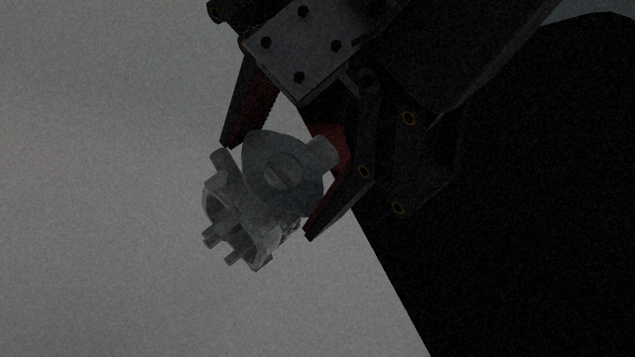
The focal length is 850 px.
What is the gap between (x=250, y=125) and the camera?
0.405m

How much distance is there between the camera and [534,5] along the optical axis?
0.236 metres

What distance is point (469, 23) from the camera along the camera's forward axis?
0.250m

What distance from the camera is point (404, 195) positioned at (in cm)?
32.4

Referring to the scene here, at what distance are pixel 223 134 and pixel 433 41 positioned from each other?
0.166 meters

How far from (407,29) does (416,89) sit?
0.022 meters

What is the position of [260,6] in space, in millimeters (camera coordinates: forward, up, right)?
(351, 71, -24)

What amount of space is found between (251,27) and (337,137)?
97.6 centimetres

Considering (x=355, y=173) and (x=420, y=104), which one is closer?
(x=420, y=104)

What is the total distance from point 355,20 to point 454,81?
3.8 centimetres

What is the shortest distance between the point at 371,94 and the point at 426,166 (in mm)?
47

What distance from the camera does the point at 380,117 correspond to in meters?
0.312

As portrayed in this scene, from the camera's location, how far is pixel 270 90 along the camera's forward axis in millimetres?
383

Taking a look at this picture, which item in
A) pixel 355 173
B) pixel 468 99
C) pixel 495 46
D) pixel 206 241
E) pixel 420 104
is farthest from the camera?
pixel 206 241

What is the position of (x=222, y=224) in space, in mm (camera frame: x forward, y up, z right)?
(404, -22, -45)

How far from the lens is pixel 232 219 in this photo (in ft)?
1.332

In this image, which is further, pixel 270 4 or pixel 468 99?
pixel 270 4

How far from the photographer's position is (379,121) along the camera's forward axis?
1.028 feet

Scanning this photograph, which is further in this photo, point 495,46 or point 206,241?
point 206,241

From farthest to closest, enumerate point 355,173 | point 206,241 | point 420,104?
point 206,241
point 355,173
point 420,104

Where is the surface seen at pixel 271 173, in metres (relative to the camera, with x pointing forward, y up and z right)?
(0.413, 0.003, -0.022)

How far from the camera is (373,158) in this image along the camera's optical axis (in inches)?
12.80

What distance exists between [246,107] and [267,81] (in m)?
0.019
